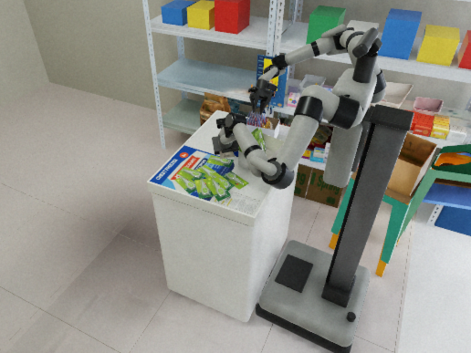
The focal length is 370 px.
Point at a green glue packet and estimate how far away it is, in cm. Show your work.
Location: (194, 173)
Endpoints: (180, 170), (202, 177)
Apparent size = √((202 − 180)² + (177 − 170)²) = 23 px
Physical size ≈ 10.8 cm
Depth = focal length × physical size ÷ apparent size = 370 × 10.8 ÷ 23 = 173.7 cm
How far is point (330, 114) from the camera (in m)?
1.14
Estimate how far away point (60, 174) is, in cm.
297.9
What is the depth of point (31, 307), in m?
2.07
